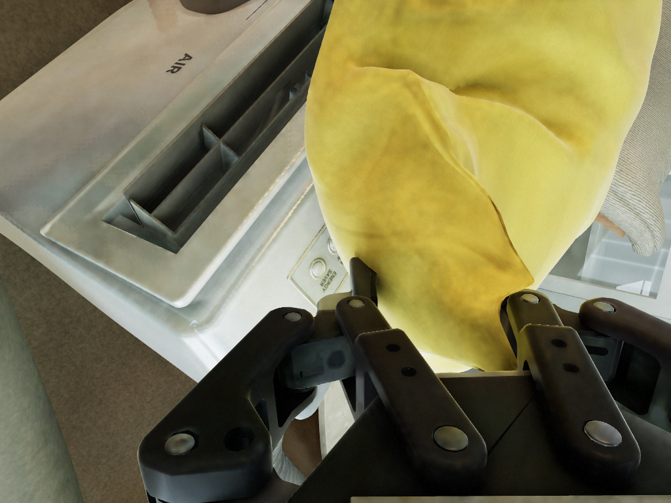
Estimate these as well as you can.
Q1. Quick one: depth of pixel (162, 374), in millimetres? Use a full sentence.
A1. The camera sees pixel (162, 374) at a depth of 1226 mm.

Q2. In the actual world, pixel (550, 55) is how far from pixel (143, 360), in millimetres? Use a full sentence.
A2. The real-world distance between pixel (550, 55) and pixel (143, 360) is approximately 1210 mm.

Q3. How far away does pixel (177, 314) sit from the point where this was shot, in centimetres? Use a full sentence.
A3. In this image, the depth of pixel (177, 314) is roughly 28.6 cm.

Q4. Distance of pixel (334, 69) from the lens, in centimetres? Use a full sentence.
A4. From the viewpoint of this photo, pixel (334, 69) is 20.4 cm away.

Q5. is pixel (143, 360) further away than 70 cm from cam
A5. yes

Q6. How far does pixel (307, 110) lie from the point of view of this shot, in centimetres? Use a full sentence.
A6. From the viewpoint of this photo, pixel (307, 110) is 21.7 cm away.

